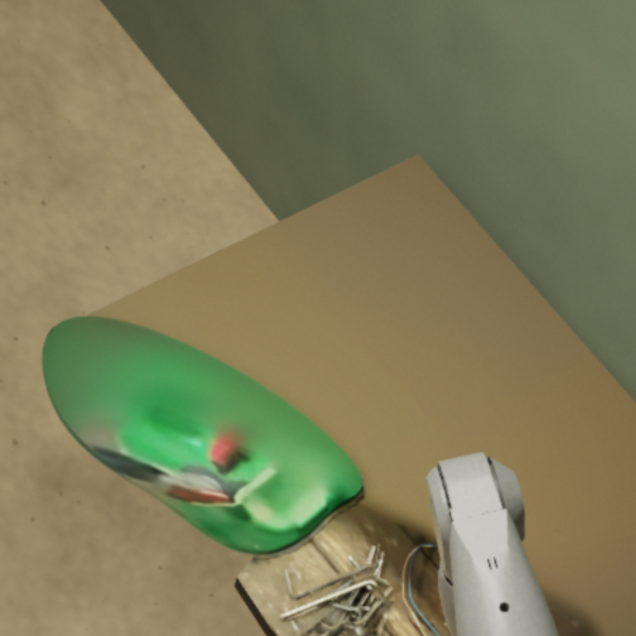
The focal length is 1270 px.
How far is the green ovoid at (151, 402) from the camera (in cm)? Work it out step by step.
Real size: about 58.9 cm
Opposite edges: (49, 331), (323, 522)
Size in pixels = sqrt((323 - 49)^2 + (522 - 331)^2) = 334 px
Depth = focal length * real size / size in pixels = 1270 * 58.9 / 334 = 224.0 cm
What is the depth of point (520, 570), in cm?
139.6
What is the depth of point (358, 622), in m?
2.109
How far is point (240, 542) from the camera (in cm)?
211.2
